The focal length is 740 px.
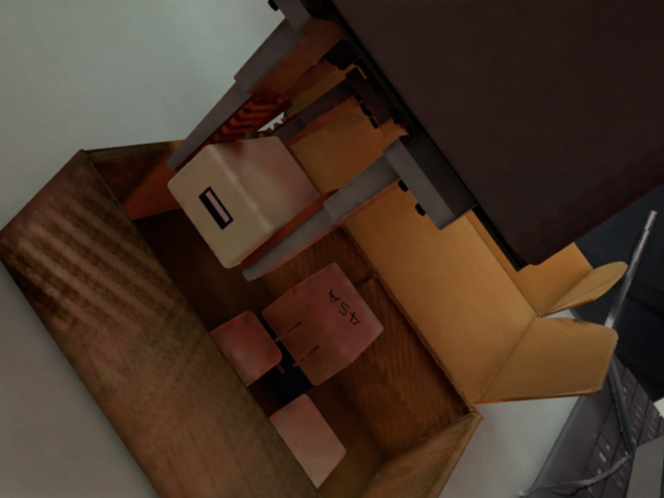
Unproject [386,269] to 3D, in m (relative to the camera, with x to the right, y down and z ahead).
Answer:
(0.026, 0.010, 0.356)

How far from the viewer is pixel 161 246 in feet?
1.08

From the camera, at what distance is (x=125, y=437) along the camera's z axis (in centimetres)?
25.6

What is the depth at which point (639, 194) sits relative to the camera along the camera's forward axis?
17.2 centimetres

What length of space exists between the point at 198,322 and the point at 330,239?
13.1 cm

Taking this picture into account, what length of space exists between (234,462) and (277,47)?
0.13 metres

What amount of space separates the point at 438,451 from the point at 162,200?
0.533ft

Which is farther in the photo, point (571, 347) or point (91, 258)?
point (571, 347)

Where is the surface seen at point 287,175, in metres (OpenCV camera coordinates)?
(-0.015, -0.025, 0.253)

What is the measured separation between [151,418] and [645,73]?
18.4 centimetres

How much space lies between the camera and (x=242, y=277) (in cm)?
36.3

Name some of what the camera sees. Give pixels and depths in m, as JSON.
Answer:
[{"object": "white plug adapter", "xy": [265, 198], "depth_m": 0.232}]

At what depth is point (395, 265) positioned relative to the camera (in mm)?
364

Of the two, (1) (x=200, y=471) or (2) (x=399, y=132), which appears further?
(2) (x=399, y=132)

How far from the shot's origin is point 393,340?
0.35 meters

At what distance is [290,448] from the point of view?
283mm

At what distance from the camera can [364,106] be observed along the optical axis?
330mm

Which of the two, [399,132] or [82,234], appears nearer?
[82,234]
